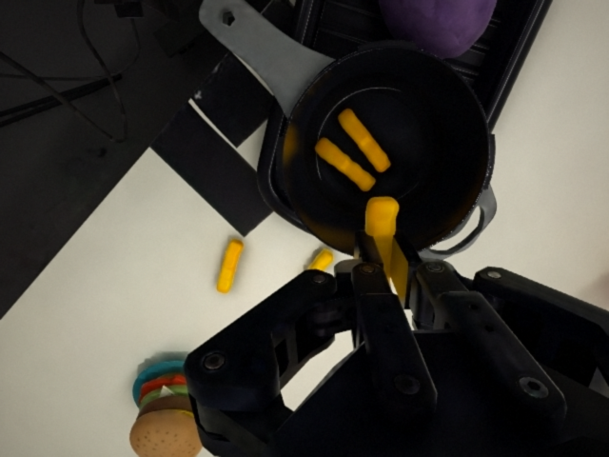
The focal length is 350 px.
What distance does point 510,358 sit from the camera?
79mm

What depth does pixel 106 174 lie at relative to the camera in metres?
1.093

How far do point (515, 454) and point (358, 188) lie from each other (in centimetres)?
22.8

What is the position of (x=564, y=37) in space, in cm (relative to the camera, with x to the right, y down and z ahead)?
(18.4, -13.5, 24.7)

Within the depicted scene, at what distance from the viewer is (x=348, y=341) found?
1.145ft

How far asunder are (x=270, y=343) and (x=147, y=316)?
0.973ft

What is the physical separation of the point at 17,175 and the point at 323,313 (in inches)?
53.07

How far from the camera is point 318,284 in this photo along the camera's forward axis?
0.119 meters

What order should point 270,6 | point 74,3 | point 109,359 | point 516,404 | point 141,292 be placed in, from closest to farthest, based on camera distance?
1. point 516,404
2. point 270,6
3. point 141,292
4. point 109,359
5. point 74,3

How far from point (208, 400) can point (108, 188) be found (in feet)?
3.939

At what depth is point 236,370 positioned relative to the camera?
0.083 m

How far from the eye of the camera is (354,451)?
2.62 inches

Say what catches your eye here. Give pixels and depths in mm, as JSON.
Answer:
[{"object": "yellow fry", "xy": [335, 158], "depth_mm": 264}, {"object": "burger patty", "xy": [180, 403], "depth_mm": 326}, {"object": "tomato slice", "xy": [145, 387], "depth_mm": 343}]

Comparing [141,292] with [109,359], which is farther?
[109,359]

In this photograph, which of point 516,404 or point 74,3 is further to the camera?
point 74,3

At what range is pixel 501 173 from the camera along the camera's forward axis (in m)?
0.284

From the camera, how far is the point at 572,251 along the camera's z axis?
308 millimetres

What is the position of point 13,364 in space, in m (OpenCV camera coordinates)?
(-0.307, 0.143, 0.370)
